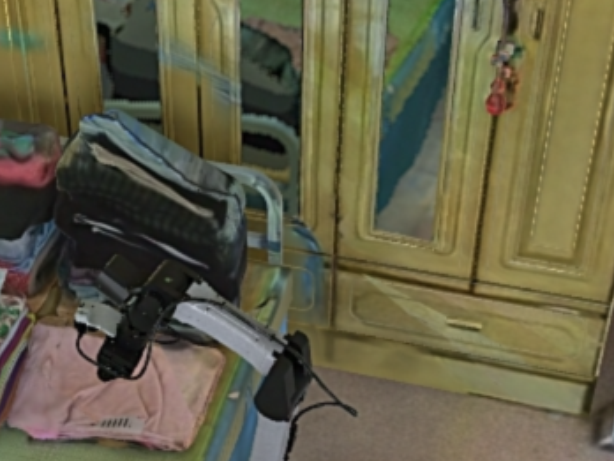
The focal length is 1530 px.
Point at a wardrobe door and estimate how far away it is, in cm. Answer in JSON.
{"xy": [553, 119], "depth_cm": 297.7}
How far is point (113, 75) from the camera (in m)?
3.224
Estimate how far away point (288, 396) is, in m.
2.421
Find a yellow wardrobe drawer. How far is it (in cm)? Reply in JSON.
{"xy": [558, 345], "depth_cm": 338.1}
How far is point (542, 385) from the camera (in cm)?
348.6
